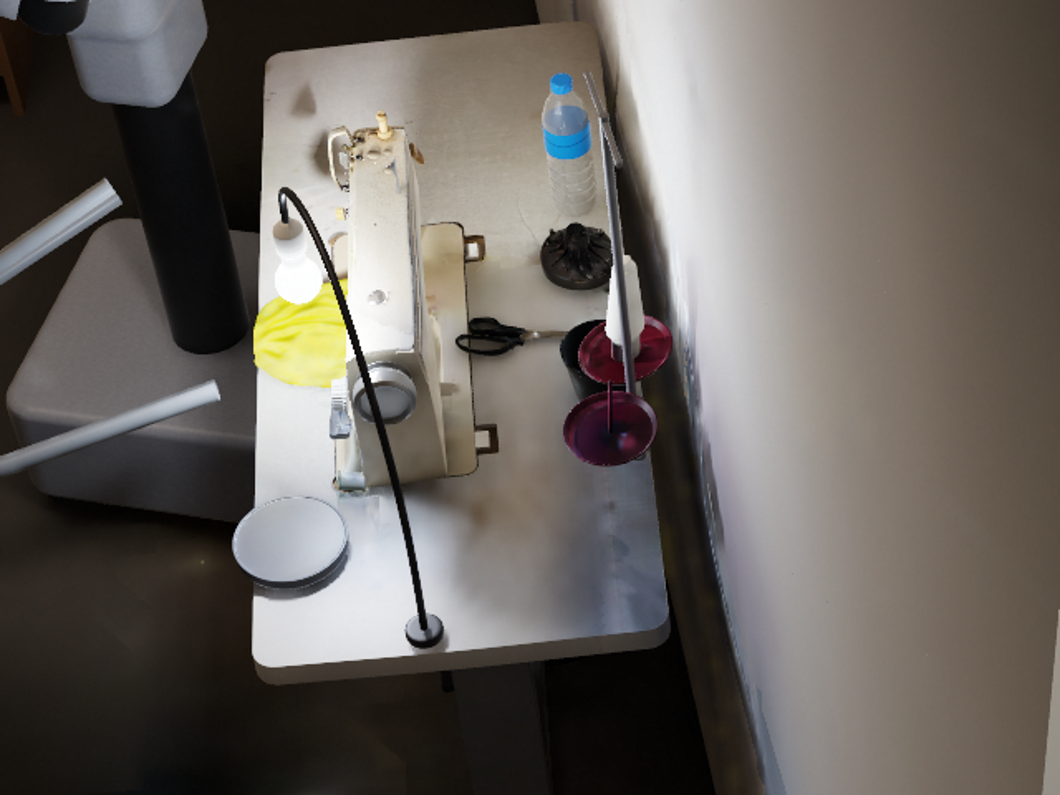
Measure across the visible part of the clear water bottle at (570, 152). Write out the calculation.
True span ≈ 6.1 cm
Opposite edges: (546, 155), (591, 150)
Span in the image = √((591 − 546)² + (155 − 150)²) = 45 px
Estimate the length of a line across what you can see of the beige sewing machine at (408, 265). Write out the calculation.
True span ≈ 49.4 cm
Opposite edges: (366, 127), (471, 473)
Span in the image = √((471 − 366)² + (473 − 127)²) = 362 px
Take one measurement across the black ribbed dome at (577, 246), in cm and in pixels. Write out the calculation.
True span ≈ 9.4 cm
Opposite edges: (577, 221), (577, 289)
Span in the image = 289 − 221 = 68 px
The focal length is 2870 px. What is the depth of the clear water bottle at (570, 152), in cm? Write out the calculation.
Distance from the camera = focal length × true span / span in the image = 2870 × 6.1 / 45 = 389.0 cm
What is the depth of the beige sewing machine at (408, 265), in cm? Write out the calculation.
Distance from the camera = focal length × true span / span in the image = 2870 × 49.4 / 362 = 391.7 cm
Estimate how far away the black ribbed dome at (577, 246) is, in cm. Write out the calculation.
Distance from the camera = focal length × true span / span in the image = 2870 × 9.4 / 68 = 396.7 cm
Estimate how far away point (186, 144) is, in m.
4.337
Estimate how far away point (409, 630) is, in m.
3.500
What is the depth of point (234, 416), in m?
4.528
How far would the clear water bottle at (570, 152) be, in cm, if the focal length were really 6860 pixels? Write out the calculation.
Distance from the camera = focal length × true span / span in the image = 6860 × 6.1 / 45 = 929.9 cm
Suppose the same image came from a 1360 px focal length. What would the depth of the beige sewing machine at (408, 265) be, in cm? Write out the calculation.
Distance from the camera = focal length × true span / span in the image = 1360 × 49.4 / 362 = 185.6 cm
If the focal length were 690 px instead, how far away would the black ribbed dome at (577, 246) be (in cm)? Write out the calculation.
Distance from the camera = focal length × true span / span in the image = 690 × 9.4 / 68 = 95.4 cm
